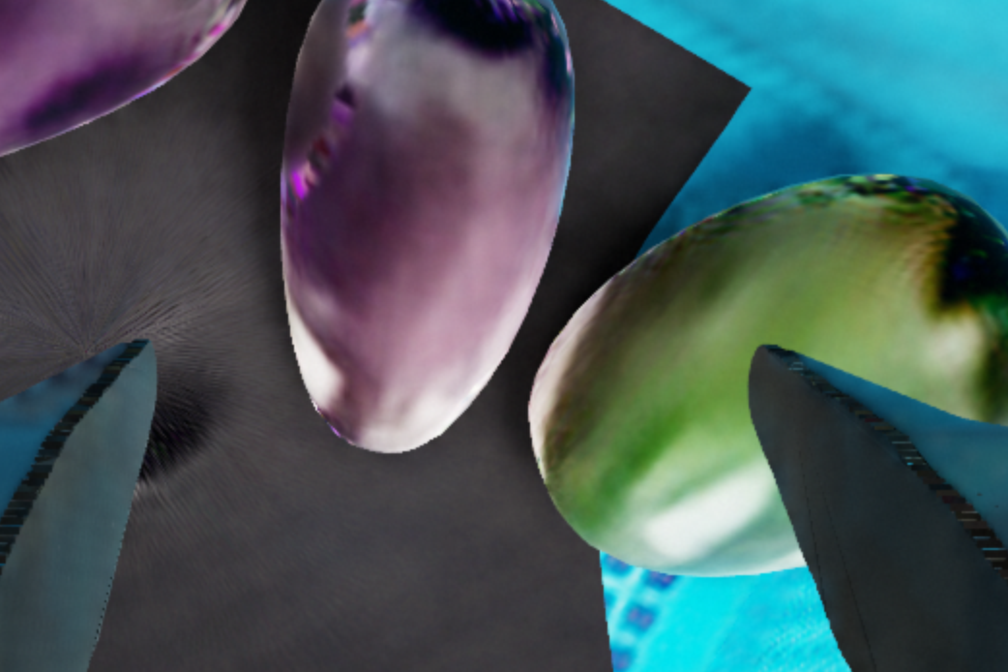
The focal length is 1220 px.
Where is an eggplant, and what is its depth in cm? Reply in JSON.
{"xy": [401, 260], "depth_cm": 16.8}
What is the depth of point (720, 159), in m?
0.215
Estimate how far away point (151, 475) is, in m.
0.209
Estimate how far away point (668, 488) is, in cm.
18.7
